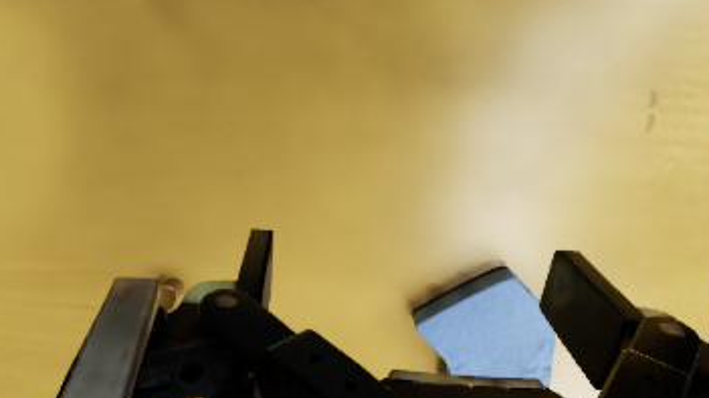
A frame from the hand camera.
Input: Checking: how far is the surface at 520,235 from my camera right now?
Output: The depth is 287 mm.
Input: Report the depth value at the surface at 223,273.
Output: About 294 mm from the camera.
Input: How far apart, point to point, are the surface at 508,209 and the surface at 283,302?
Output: It comes to 135 mm.
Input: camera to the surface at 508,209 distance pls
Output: Roughly 284 mm.
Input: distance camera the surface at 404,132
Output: Close to 275 mm.
